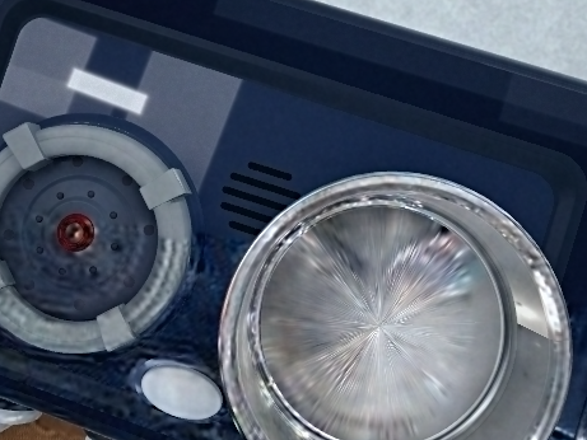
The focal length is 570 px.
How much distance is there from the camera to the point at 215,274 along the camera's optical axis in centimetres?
20.7

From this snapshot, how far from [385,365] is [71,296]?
11.3cm

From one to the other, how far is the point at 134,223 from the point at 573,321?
158mm

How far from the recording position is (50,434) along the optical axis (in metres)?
0.25

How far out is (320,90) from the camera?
204 mm

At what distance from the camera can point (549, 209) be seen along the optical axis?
0.665 ft

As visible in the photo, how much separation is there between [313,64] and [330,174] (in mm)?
40

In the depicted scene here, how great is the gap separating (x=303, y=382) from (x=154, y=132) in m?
0.10

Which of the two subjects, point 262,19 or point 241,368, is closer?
point 241,368

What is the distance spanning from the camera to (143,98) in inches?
8.16

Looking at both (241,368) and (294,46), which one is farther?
(294,46)

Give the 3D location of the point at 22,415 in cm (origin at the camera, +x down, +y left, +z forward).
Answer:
(7.5, 10.5, 22.4)

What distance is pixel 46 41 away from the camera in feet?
0.68

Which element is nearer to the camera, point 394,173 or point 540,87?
point 394,173

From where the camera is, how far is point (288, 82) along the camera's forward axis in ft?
0.67

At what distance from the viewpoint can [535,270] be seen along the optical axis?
163mm

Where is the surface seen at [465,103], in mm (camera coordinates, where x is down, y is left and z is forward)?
(-41, -61, 201)
